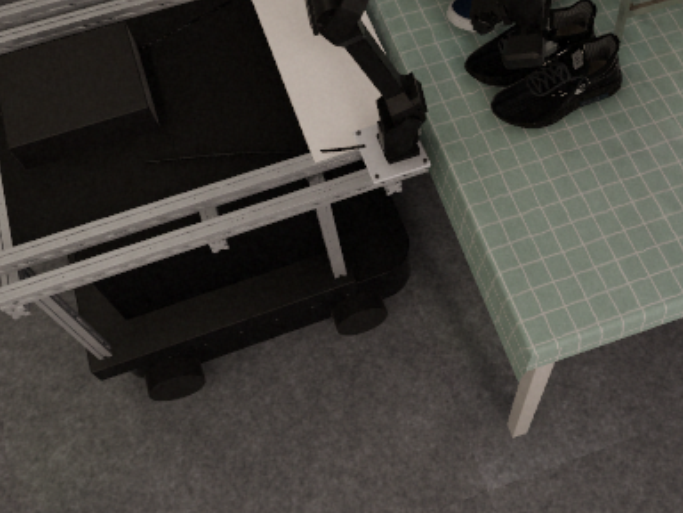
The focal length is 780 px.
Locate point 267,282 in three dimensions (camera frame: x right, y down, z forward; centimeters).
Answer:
(-17.5, 6.3, 190.5)

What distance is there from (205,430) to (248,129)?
2.782 feet

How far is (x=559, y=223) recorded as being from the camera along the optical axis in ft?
4.363

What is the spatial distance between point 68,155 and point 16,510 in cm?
95.0

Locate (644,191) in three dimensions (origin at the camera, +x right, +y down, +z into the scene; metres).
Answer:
(0.542, -0.117, 1.342)

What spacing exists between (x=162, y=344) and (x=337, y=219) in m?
0.528

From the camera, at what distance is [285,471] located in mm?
1940

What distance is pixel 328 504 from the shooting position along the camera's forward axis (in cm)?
188.9

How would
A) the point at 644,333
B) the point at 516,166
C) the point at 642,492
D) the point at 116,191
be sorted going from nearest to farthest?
the point at 516,166, the point at 116,191, the point at 642,492, the point at 644,333

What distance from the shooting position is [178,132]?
155.5cm

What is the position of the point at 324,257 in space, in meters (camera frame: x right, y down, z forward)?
(-0.039, 0.003, 1.919)

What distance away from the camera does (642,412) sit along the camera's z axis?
189.7cm

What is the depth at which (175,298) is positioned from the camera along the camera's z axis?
188.2cm

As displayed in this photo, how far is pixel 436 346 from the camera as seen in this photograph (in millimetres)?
2044

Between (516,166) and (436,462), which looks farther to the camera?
(436,462)

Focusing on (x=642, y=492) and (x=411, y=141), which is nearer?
(x=411, y=141)

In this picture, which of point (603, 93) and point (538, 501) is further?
point (538, 501)

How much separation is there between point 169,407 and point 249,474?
11.11 inches

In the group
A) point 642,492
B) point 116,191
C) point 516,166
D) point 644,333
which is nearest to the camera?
point 516,166

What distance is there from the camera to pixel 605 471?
6.045 feet

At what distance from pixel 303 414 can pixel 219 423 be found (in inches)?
8.36

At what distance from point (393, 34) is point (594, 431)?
1081mm

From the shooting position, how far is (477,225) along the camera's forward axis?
134.8 centimetres
